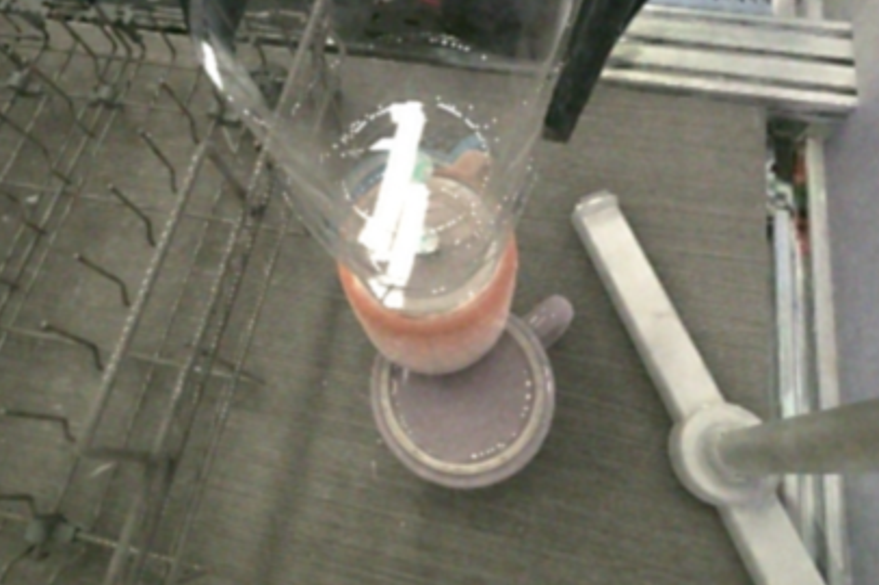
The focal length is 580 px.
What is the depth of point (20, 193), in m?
0.505
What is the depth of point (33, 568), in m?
0.381
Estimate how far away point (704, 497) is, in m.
0.350
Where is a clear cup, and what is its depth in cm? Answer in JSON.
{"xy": [438, 20], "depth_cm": 17.4}
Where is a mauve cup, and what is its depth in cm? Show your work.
Location: (490, 404)
Edges: (381, 435), (553, 380)
Size in pixels = √((553 − 381)² + (435 − 380)²) = 181 px
Physical size ≈ 10.0 cm
Depth = focal length × physical size ÷ size in pixels = 580 × 10.0 ÷ 181 = 32.0 cm
